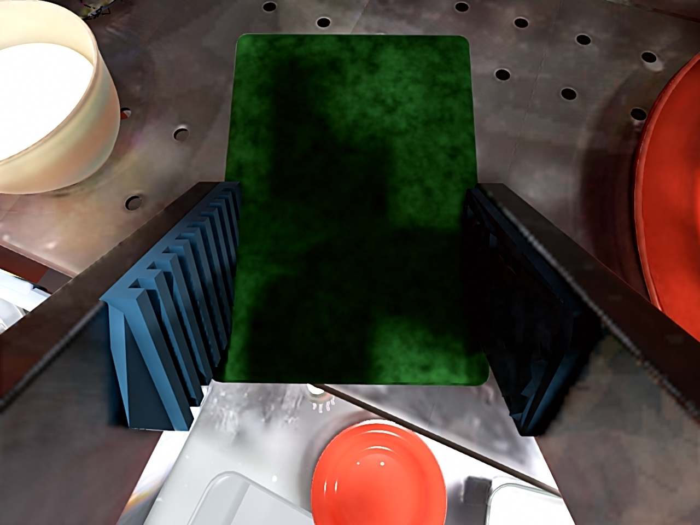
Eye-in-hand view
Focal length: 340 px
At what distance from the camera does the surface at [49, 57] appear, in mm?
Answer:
around 166 mm
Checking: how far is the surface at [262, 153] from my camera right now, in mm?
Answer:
around 75 mm
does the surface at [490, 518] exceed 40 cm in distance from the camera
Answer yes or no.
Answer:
yes
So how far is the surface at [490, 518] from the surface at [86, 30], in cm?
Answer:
around 68.5 cm
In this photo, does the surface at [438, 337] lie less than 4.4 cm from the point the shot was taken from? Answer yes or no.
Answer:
no
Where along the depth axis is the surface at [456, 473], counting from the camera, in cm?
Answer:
around 50.8 cm
